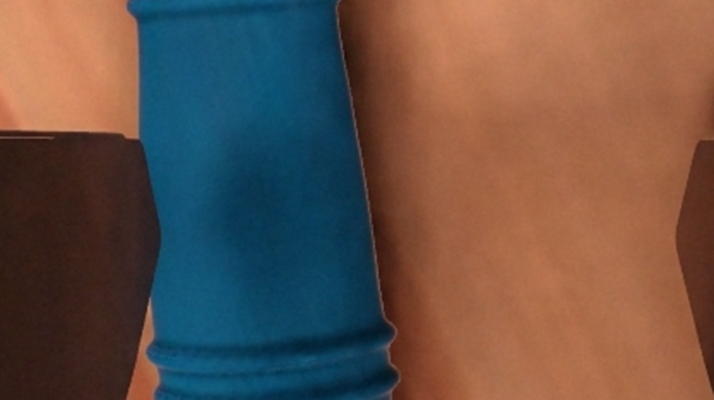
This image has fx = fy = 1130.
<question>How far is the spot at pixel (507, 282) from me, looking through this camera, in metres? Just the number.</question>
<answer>0.12</answer>
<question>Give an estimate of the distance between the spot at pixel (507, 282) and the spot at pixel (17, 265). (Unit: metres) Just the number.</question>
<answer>0.07</answer>
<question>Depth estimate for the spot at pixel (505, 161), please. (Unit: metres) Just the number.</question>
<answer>0.12</answer>
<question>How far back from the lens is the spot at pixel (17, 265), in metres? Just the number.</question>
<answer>0.06</answer>
